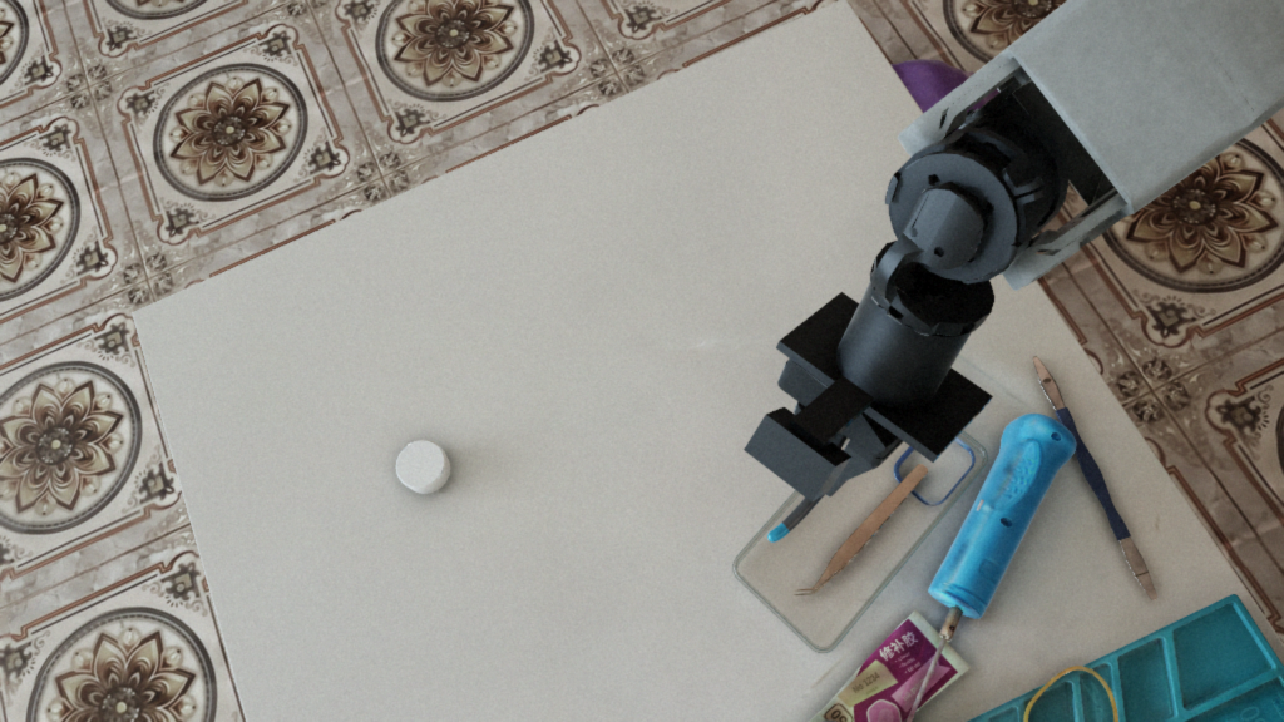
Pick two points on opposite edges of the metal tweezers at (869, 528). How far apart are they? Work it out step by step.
Physical size: about 11.5 cm
Endpoints: (805, 595), (927, 468)
Apparent size = sqrt((927 - 805)^2 + (595 - 468)^2) = 176 px
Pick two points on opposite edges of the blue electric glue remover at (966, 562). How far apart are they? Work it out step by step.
Physical size: about 3.4 cm
Endpoints: (948, 552), (1000, 581)
Apparent size = sqrt((1000 - 948)^2 + (581 - 552)^2) = 60 px
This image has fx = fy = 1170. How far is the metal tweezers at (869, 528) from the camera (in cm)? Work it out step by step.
Depth = focal length * physical size / apparent size = 1170 * 11.5 / 176 = 76.4 cm
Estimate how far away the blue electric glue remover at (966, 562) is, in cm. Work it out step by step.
Depth = focal length * physical size / apparent size = 1170 * 3.4 / 60 = 66.3 cm
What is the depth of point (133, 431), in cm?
168.8
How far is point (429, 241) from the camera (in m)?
0.86
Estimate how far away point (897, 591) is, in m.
0.72
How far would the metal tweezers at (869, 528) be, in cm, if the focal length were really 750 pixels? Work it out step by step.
Depth = focal length * physical size / apparent size = 750 * 11.5 / 176 = 49.0 cm
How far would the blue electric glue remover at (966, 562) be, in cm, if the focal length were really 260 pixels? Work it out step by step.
Depth = focal length * physical size / apparent size = 260 * 3.4 / 60 = 14.7 cm
